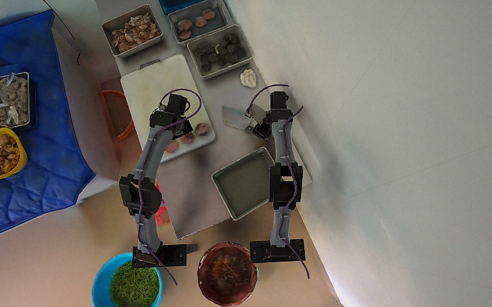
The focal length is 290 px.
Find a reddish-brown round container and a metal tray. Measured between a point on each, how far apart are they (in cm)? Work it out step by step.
Reddish-brown round container: pixel (234, 265), depth: about 157.3 cm
Metal tray: pixel (241, 196), depth: about 117.1 cm
Offset across the image: about 44.4 cm
Depth offset = 157.3 - 117.1 = 40.2 cm
Total distance = sqrt(offset across the image^2 + depth offset^2) = sqrt(44.4^2 + 40.2^2) = 59.9 cm
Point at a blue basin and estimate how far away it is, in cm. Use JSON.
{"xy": [102, 276], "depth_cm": 160.9}
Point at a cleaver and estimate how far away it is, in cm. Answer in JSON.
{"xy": [235, 115], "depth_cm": 126.4}
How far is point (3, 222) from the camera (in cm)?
122.3
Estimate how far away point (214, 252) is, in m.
1.597
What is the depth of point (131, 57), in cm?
136.3
